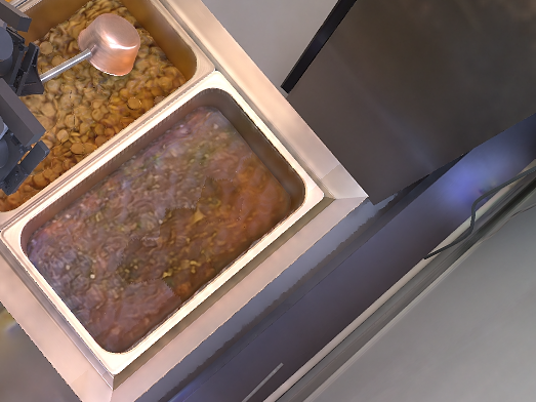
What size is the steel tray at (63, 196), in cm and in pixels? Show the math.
Real size ≈ 53.1 cm
Opposite edges: (55, 305), (269, 130)
Apparent size = √((269 - 55)² + (305 - 130)²) = 276 px
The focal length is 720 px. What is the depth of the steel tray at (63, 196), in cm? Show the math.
Depth = focal length · real size / apparent size = 720 · 53.1 / 276 = 138.5 cm
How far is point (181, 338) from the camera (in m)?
1.294
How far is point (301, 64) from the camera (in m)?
2.002
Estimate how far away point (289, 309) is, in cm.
190.0
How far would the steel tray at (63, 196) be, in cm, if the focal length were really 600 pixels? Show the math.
Depth = focal length · real size / apparent size = 600 · 53.1 / 276 = 115.4 cm
